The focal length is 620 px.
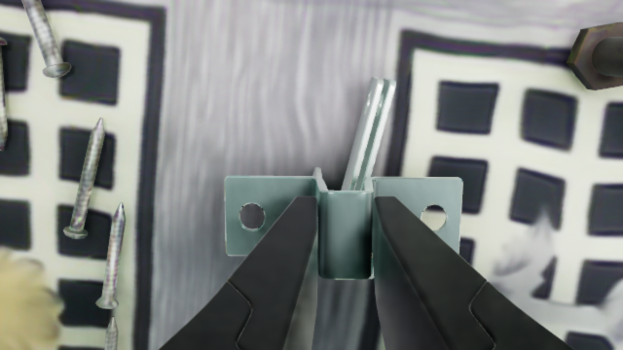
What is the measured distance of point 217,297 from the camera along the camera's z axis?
0.275 feet

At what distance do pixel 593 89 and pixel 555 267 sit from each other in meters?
0.045

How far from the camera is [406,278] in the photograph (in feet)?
0.299

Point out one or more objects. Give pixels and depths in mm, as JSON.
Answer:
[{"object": "metal fastener", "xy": [40, 31], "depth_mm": 138}]

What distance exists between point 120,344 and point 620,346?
0.129 metres

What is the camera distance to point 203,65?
0.145m

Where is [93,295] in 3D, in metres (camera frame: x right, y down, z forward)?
(-0.055, 0.030, 0.157)

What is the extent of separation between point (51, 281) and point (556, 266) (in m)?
0.127

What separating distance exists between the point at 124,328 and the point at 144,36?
7.4 cm

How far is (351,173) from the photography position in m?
0.138

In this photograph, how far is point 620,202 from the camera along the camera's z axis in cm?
15.2

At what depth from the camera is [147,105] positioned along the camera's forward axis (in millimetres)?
146

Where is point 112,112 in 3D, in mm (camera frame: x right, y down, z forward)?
(-47, -15, 146)

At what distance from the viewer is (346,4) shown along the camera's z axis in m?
0.142

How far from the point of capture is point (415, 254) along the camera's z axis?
9.5cm
